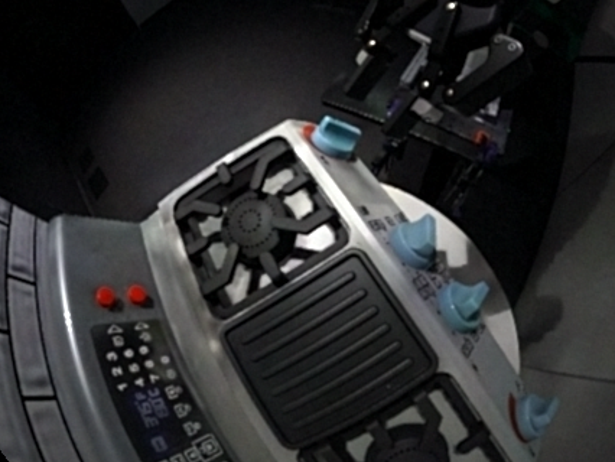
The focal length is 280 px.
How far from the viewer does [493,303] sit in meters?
0.47

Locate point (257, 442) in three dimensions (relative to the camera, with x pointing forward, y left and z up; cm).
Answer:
(16.1, 3.9, -15.3)

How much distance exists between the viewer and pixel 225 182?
224mm

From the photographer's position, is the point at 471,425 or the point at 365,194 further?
the point at 365,194

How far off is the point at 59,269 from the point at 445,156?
2.817 feet

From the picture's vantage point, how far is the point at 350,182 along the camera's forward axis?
0.737 ft

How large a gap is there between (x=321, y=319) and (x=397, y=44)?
8.04 inches

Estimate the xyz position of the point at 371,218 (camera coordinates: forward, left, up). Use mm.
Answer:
(206, -48, 9)

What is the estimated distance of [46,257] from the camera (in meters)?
0.15

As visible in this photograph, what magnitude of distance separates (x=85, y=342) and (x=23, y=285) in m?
0.06

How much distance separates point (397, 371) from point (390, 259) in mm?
77

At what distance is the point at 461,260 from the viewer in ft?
1.68

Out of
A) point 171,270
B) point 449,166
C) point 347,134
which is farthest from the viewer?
point 449,166

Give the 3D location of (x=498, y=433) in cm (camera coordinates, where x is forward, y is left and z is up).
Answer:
(12.7, -12.9, -14.7)

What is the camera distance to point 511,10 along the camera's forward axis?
0.319 ft

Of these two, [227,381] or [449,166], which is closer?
[227,381]

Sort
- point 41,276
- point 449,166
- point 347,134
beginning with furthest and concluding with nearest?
point 449,166
point 347,134
point 41,276

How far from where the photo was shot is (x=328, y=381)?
164 millimetres

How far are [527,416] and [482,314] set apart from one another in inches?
15.44

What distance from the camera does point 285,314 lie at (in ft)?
0.60

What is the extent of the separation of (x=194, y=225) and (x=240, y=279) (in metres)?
0.07

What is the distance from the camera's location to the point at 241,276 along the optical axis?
0.24m

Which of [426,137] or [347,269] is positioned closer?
[347,269]
